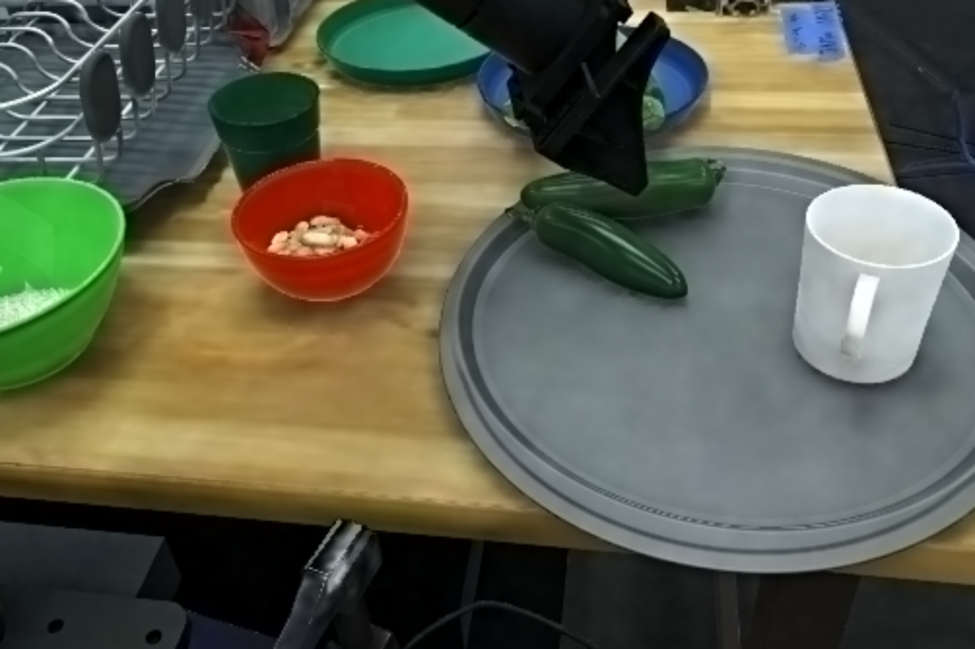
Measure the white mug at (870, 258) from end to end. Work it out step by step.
Real size ≈ 10.6 cm
Opposite edges: (827, 374), (896, 188)
Size in the image = √((896 − 827)² + (374 − 188)²) = 198 px
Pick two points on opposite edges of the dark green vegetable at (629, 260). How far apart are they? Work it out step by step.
Real size ≈ 11.4 cm
Opposite edges: (534, 208), (687, 292)
Size in the image = √((687 − 534)² + (292 − 208)²) = 175 px
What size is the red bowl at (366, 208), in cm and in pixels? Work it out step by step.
Real size ≈ 10.3 cm
Opposite edges: (233, 229), (405, 229)
Size in the image = 405 − 233 = 172 px
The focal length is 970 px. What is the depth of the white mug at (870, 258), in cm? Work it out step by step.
Distance from the camera = focal length × real size ÷ size in the image = 970 × 10.6 ÷ 198 = 51.9 cm
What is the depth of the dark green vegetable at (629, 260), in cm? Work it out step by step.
Distance from the camera = focal length × real size ÷ size in the image = 970 × 11.4 ÷ 175 = 63.2 cm
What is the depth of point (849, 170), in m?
0.66
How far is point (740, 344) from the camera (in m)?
0.55
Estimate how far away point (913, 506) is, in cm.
44.2
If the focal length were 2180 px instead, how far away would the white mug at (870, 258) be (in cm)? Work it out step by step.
Distance from the camera = focal length × real size ÷ size in the image = 2180 × 10.6 ÷ 198 = 116.7 cm
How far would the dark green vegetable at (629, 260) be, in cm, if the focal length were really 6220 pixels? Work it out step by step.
Distance from the camera = focal length × real size ÷ size in the image = 6220 × 11.4 ÷ 175 = 405.2 cm
